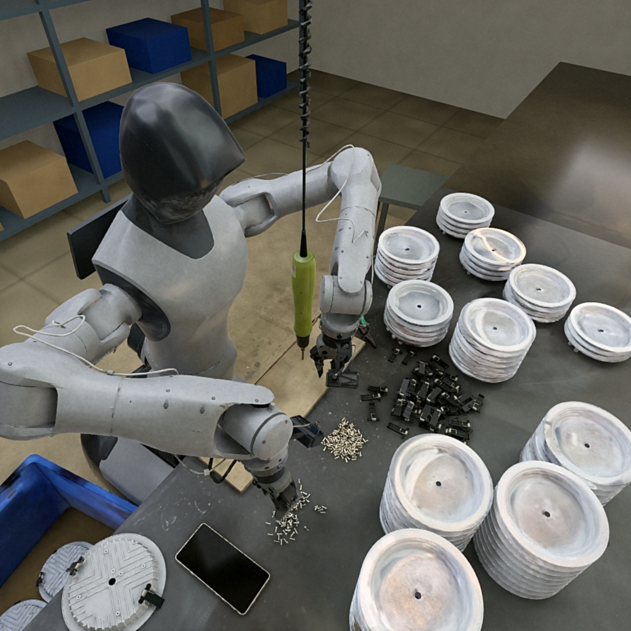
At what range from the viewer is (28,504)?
4.748 ft

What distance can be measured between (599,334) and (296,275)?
2.985 ft

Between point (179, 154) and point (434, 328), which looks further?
point (434, 328)

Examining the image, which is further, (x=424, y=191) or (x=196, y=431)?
(x=424, y=191)

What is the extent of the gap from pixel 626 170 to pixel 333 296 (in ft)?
5.792

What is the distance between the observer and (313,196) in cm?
111.7

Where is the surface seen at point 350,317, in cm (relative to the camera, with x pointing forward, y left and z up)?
(101.7, -7.5, -0.5)

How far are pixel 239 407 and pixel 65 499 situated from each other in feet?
4.110

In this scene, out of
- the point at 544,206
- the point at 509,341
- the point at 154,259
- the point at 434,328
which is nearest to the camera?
the point at 154,259

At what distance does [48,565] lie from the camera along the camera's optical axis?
1439 mm

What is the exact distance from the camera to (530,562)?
760 millimetres

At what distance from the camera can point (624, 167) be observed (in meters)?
2.017

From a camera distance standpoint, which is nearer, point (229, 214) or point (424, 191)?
point (229, 214)

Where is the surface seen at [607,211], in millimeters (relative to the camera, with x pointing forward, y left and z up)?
(1773, -1103, 392)

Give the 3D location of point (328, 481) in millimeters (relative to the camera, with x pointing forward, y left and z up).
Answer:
(1005, -28, -355)

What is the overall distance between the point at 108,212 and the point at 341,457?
0.746 m

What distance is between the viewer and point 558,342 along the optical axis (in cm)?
130.2

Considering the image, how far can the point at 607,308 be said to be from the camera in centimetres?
129.7

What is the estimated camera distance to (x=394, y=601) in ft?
2.238

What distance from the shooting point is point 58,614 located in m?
0.824

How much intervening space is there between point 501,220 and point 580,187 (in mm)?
463

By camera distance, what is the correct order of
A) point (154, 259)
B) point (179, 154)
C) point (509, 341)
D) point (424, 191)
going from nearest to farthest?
point (179, 154) → point (154, 259) → point (509, 341) → point (424, 191)

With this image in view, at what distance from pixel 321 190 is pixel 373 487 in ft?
2.225
